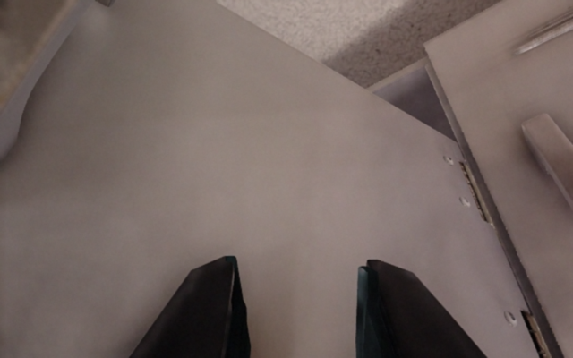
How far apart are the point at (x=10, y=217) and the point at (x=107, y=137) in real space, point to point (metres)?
0.035 m.

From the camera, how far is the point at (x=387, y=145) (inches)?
8.2 in.

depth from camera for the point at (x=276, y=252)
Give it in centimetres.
12.4 cm.

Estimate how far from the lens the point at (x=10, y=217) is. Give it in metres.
0.090 m.

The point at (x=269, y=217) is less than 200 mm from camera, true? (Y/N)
Y.

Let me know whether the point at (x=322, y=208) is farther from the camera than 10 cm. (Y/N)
Y.

